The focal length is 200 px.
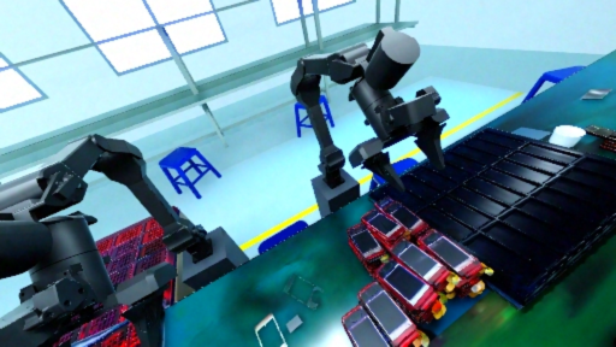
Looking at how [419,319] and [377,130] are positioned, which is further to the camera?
[419,319]

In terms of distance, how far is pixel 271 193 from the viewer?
1899 mm

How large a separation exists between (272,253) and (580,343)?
647mm

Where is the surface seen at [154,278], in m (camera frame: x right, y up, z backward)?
(-0.188, -0.129, -0.245)

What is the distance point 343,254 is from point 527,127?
2.900ft

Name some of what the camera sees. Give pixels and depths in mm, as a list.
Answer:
- phone [359,231]: 538 mm

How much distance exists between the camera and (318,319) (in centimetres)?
46.1

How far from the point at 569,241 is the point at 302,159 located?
188.6cm

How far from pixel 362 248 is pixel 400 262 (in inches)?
3.36

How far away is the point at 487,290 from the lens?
1.425 feet

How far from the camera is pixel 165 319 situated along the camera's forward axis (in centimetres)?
53.2

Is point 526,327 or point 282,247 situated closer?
point 526,327

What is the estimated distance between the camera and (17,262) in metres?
0.19

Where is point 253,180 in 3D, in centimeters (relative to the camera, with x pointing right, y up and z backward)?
(-57.7, -7.0, -210.8)

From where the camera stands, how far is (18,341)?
0.573 feet

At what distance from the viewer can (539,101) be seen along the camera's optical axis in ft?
2.87

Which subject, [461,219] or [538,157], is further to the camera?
[538,157]

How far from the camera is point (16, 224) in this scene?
201 millimetres
